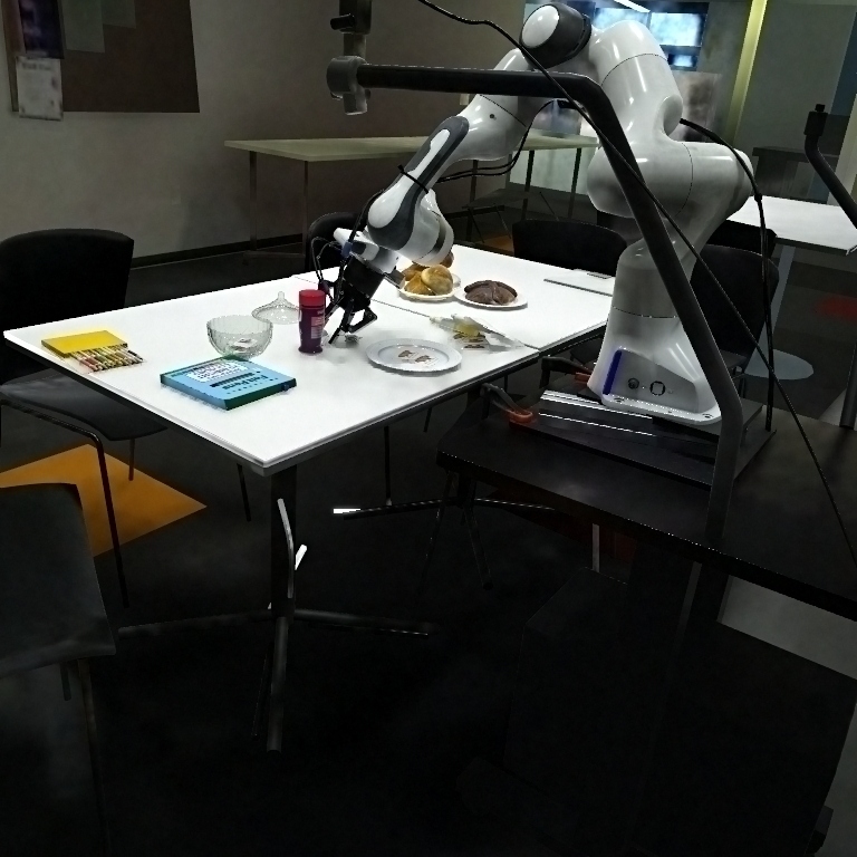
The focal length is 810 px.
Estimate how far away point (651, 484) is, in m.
1.147
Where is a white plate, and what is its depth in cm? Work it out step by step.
Pixel: (382, 354)
Edge pixels: (366, 350), (461, 359)
Apparent size = √((461 − 366)² + (359 − 350)²) = 95 px
Actual size ≈ 18.9 cm
Depth = focal length × actual size / apparent size = 810 × 18.9 / 95 = 161.1 cm
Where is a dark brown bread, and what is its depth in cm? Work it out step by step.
Pixel: (493, 290)
Edge pixels: (464, 289), (516, 295)
Apparent size = √((516 − 464)² + (295 − 289)²) = 52 px
Actual size ≈ 14.0 cm
Depth = focal length × actual size / apparent size = 810 × 14.0 / 52 = 218.1 cm
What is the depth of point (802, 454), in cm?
128.3
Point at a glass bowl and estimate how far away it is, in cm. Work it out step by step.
Pixel: (239, 343)
Edge pixels: (208, 336), (271, 336)
Apparent size = 271 − 208 = 63 px
Actual size ≈ 11.5 cm
Depth = focal length × actual size / apparent size = 810 × 11.5 / 63 = 147.9 cm
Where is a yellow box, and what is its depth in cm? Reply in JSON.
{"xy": [61, 349], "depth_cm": 146.0}
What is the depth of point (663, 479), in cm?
116.7
